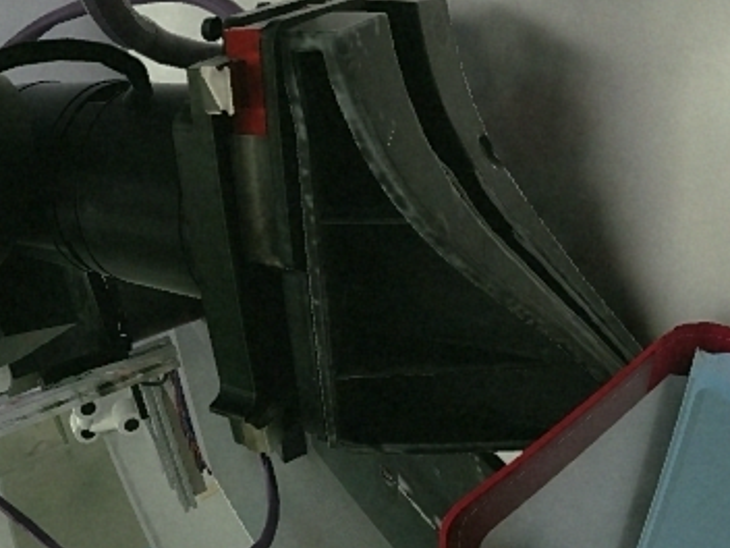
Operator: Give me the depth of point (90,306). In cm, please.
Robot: Around 37.2 cm.
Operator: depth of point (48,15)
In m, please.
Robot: Roughly 0.210 m from the viewpoint.
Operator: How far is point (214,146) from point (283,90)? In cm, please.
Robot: That's roughly 1.7 cm.
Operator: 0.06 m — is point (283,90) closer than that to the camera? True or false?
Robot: False.
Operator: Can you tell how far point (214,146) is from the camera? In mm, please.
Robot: Its depth is about 127 mm.
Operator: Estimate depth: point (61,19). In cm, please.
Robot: About 21.1 cm from the camera.
